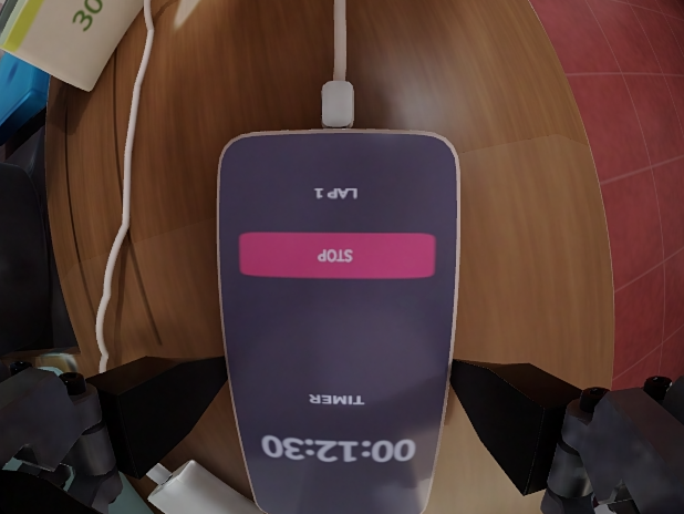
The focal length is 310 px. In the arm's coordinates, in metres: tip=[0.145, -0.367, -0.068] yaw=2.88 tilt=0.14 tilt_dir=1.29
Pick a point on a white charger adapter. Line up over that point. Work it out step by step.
White charger adapter: at (220, 503)
Where the gripper would land: (340, 341)
Error right in the picture ≈ -0.067 m
Error up in the picture ≈ -0.101 m
Picture right, in the arm's axes = (cos(yaw), sin(yaw)) = (cos(2.88), sin(2.88)) = (-0.966, 0.259)
Picture up, in the arm's axes = (-sin(yaw), cos(yaw)) = (-0.259, -0.966)
Move = error right × picture right + error up × picture up = -0.067 × (-0.966, 0.259) + (-0.101) × (-0.259, -0.966) = (0.091, 0.080) m
Goal = tip + move = (0.145, -0.367) + (0.091, 0.080) = (0.236, -0.287) m
Length of the move = √(0.091² + 0.080²) = 0.121 m
Already lined up (within 0.02 m)? 0.121 ≥ 0.02, so no
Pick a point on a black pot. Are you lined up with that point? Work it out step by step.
Black pot: at (13, 234)
Where the gripper would land: (340, 341)
Error right in the picture ≈ -0.213 m
Error up in the picture ≈ 0.045 m
Picture right, in the arm's axes = (cos(yaw), sin(yaw)) = (cos(2.88), sin(2.88)) = (-0.966, 0.259)
Picture up, in the arm's axes = (-sin(yaw), cos(yaw)) = (-0.259, -0.966)
Move = error right × picture right + error up × picture up = -0.213 × (-0.966, 0.259) + 0.045 × (-0.259, -0.966) = (0.194, -0.099) m
Goal = tip + move = (0.145, -0.367) + (0.194, -0.099) = (0.339, -0.466) m
Length of the move = √(0.194² + (-0.099)²) = 0.218 m
Lined up (within 0.02 m)? 0.218 ≥ 0.02, so no
